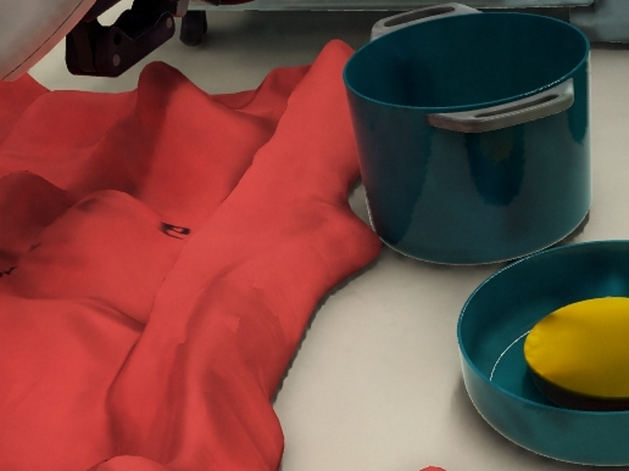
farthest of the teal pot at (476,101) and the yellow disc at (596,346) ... The teal pot.
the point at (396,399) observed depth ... 0.48 meters.
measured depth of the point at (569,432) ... 0.41 meters.
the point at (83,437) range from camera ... 0.47 meters.
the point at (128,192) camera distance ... 0.64 meters.
